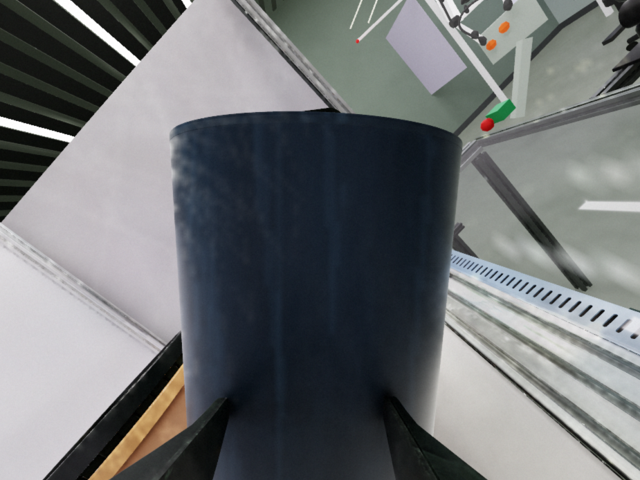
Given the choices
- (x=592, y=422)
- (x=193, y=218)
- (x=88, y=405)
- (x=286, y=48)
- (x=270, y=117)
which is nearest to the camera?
(x=270, y=117)

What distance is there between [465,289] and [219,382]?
1.349 feet

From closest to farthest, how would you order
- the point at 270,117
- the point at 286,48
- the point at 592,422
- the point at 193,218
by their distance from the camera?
1. the point at 270,117
2. the point at 193,218
3. the point at 592,422
4. the point at 286,48

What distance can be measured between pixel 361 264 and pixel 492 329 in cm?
32.0

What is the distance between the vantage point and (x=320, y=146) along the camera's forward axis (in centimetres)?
11.1

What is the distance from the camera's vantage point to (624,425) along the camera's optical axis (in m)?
0.20

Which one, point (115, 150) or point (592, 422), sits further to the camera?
point (115, 150)

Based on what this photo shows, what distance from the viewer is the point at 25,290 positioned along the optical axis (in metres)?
0.74

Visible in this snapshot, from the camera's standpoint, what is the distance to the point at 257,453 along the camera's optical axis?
0.467 ft

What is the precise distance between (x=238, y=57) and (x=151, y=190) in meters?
0.51

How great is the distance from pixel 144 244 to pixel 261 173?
93.3 cm

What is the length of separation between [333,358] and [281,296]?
0.140ft

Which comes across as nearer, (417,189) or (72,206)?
(417,189)

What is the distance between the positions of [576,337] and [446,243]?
249 millimetres

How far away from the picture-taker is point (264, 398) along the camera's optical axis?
5.33 inches

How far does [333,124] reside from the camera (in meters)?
0.11

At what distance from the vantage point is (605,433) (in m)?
0.21

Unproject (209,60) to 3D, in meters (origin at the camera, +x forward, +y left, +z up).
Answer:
(0.780, 0.340, 0.559)

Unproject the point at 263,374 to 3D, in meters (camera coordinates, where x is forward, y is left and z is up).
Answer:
(0.133, 0.030, -0.071)

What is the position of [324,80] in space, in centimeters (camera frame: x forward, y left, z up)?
(79.5, -1.5, 50.9)

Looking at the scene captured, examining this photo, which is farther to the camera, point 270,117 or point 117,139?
point 117,139

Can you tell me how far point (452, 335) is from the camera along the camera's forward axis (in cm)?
37.7

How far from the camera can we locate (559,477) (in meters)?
0.20
